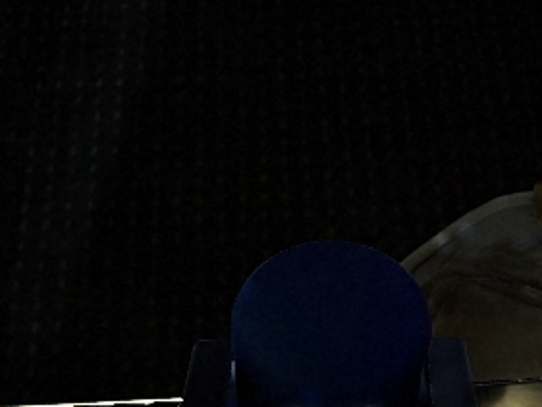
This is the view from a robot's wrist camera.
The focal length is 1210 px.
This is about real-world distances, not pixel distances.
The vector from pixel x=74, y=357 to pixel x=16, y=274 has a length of 13 centimeters.
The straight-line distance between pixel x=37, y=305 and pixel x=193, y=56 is 40 centimeters.
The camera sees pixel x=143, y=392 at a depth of 126 centimeters.
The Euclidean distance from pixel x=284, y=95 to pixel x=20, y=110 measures 33 centimeters.
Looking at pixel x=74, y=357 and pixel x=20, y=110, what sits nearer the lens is pixel x=74, y=357.
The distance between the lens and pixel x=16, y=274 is 136 centimeters.
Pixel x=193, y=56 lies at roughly 156 centimeters from the camera.
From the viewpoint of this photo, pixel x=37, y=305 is 133 centimeters away.
